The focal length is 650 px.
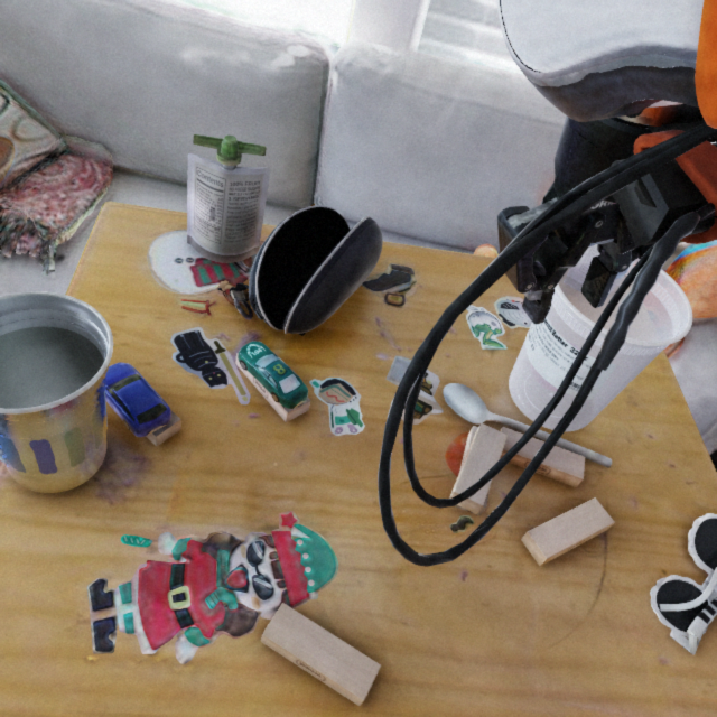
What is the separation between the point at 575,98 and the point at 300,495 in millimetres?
358

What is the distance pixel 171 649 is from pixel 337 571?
0.121 m

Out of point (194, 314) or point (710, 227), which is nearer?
point (710, 227)

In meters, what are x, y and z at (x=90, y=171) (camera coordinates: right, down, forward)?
(-0.612, -0.425, 1.474)

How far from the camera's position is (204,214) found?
2.025 feet

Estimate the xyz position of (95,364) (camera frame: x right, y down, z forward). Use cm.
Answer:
(-18.2, 0.4, 44.7)

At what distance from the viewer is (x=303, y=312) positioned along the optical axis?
563 mm

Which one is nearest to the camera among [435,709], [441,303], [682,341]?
[435,709]

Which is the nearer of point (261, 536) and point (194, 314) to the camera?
point (261, 536)

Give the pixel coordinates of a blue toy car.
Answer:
(123, 390)

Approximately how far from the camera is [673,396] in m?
0.651

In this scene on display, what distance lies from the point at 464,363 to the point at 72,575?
1.241ft

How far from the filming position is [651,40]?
0.182m

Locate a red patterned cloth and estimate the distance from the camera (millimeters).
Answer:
(78, 188), 1437 millimeters

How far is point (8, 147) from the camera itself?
136.2cm

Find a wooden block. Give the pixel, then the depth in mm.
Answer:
(583, 523), 514 mm

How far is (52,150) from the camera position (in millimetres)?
1482

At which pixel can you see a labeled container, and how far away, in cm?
[220,219], 61.3 cm

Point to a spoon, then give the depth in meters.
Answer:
(456, 401), 0.580 meters

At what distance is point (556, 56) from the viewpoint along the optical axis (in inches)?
8.57

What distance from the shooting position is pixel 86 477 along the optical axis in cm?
46.7

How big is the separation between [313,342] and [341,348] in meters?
0.027
